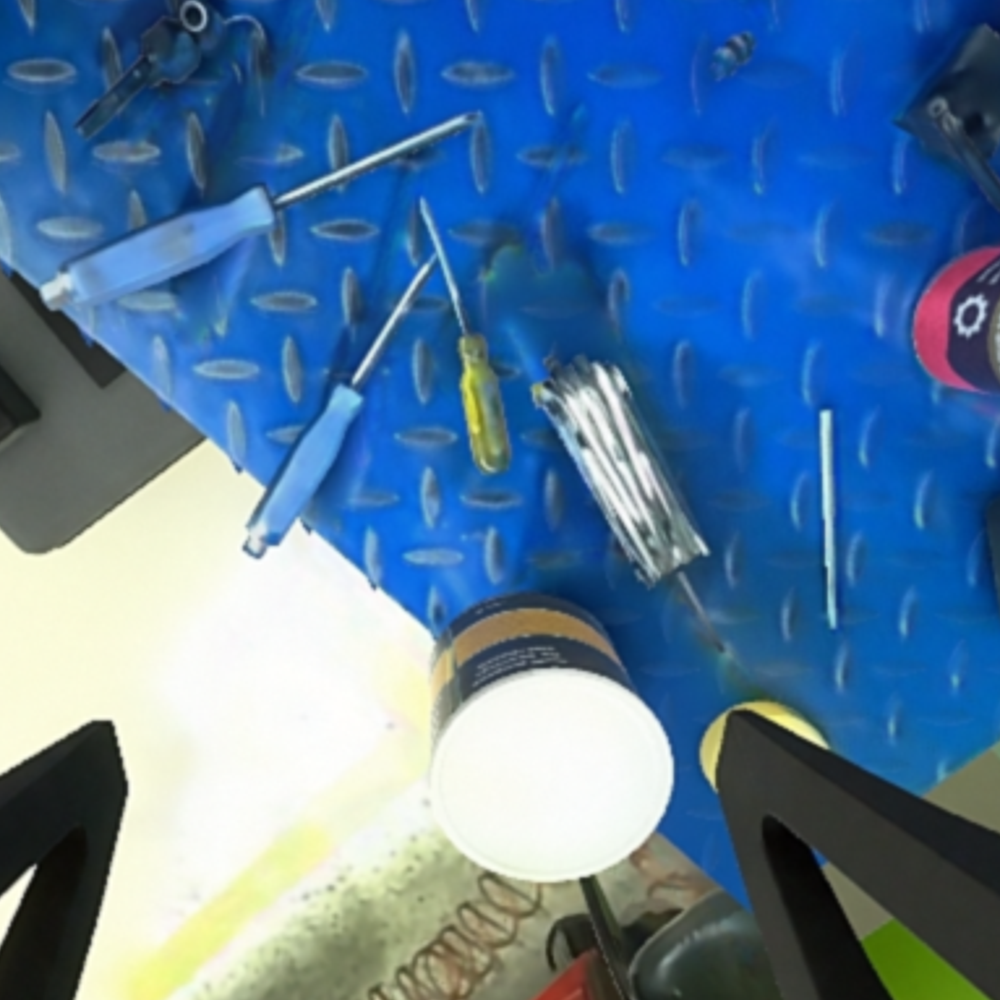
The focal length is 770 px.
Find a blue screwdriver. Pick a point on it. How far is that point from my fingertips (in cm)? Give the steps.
Where the fingertips would meet: at (419, 748), depth ~ 11.5 cm
Blue screwdriver: at (194, 238), depth ~ 32.9 cm
Forward = object depth - fingertip depth = 32.9 - 11.5 = 21.4 cm
Right of the fingertips ~ -8.9 cm
Down from the fingertips ~ -15.9 cm
Total distance = sqrt(forward**2 + right**2 + down**2) = sqrt(21.4**2 + (-8.9)**2 + (-15.9)**2) = 28.1 cm
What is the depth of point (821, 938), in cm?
9.3
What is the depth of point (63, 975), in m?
0.096
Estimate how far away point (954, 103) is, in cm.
31.2
